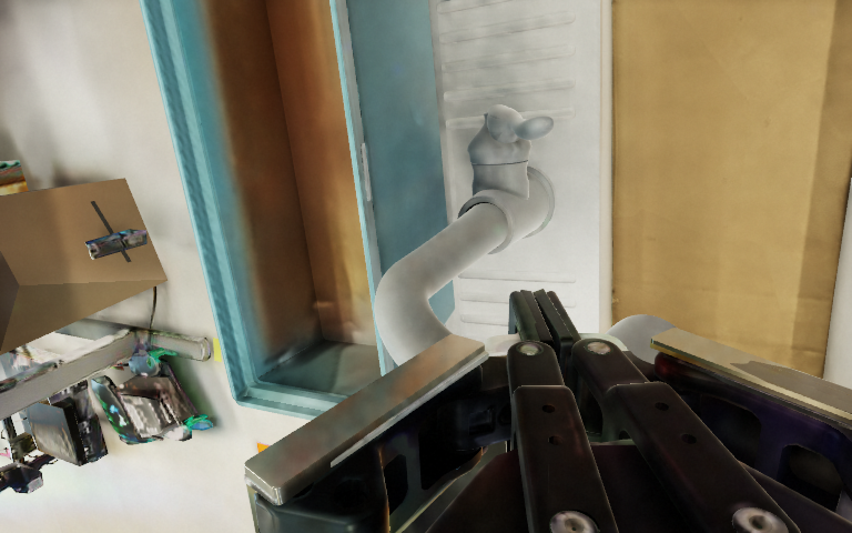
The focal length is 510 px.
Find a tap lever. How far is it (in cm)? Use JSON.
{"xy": [500, 134], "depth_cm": 28.0}
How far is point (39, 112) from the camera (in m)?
1.450
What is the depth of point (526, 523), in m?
0.079
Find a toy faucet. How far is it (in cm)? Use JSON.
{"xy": [422, 271], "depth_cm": 19.6}
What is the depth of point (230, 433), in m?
1.535
